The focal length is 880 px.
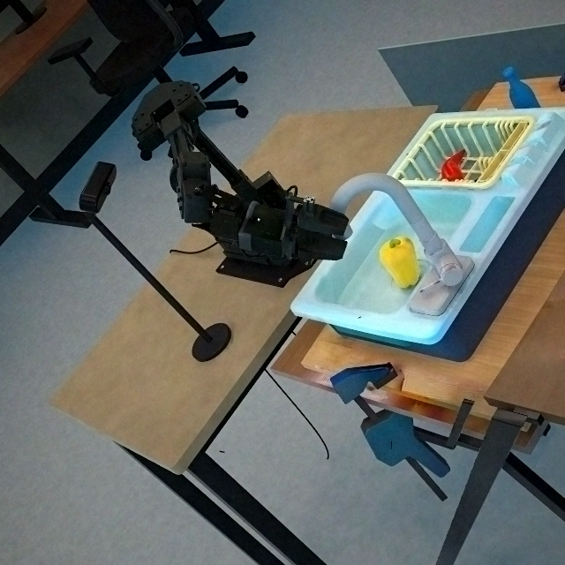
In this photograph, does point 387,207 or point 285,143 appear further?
point 285,143

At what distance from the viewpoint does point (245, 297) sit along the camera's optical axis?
4.853 feet

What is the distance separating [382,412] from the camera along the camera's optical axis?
3.761 ft

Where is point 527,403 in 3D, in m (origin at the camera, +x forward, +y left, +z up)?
(0.855, -0.239, -0.118)

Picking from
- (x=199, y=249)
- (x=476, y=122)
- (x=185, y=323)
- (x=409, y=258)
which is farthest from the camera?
(x=199, y=249)

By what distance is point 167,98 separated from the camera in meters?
1.197

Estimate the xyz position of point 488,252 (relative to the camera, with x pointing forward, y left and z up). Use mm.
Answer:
(1035, -244, 35)

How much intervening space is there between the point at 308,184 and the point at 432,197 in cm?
46.1

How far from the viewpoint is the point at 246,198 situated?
4.576ft

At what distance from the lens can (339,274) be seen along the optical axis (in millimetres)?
1208

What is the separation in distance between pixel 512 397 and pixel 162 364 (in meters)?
0.751

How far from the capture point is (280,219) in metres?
0.957

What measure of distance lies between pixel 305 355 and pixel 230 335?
0.652 feet

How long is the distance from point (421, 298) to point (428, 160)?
1.088 ft

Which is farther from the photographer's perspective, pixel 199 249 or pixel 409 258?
pixel 199 249

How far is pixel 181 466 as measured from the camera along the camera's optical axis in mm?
1286

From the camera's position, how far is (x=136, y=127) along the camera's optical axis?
120.0cm
